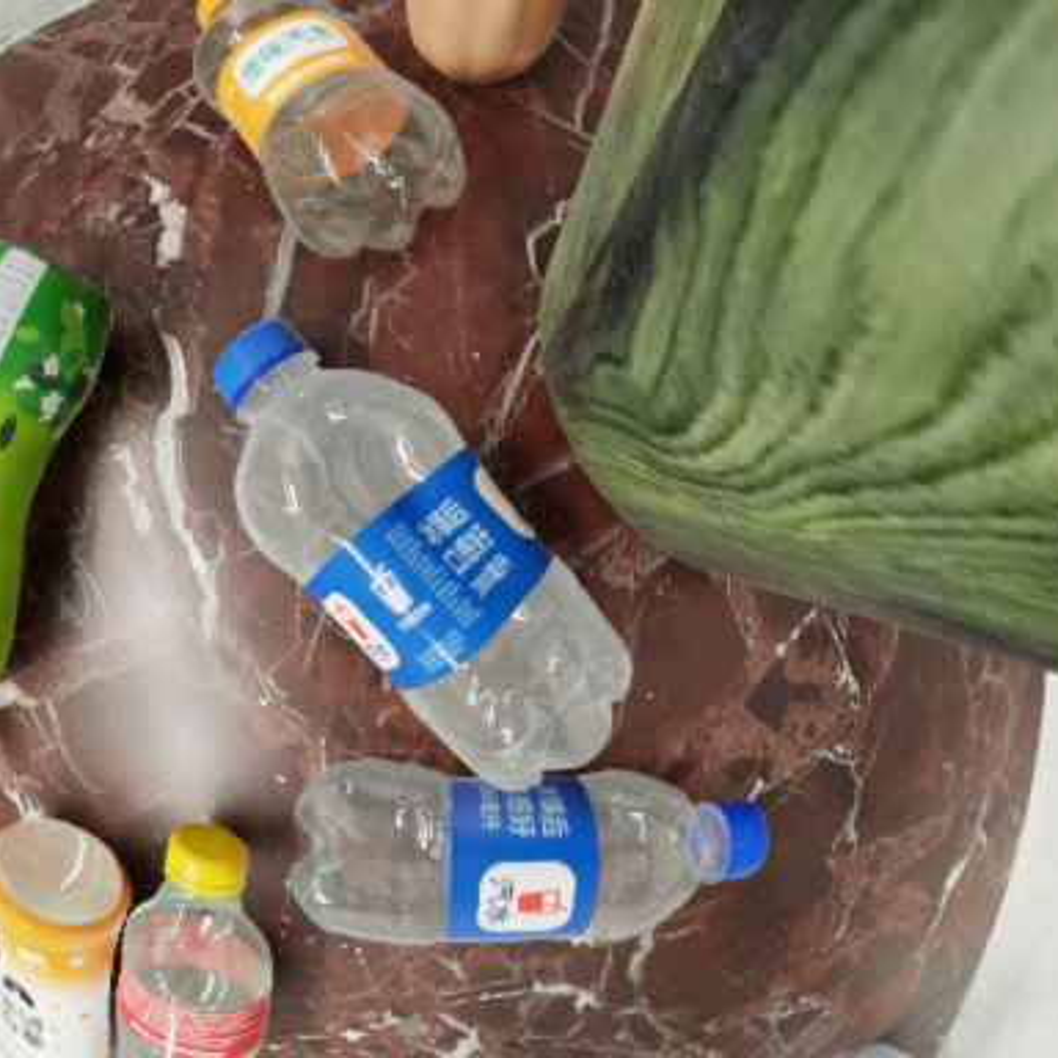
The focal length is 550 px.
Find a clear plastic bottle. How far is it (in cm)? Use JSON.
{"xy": [398, 571], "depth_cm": 12.6}
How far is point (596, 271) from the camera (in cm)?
11.0
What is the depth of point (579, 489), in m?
0.190
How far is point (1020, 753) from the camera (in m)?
0.226
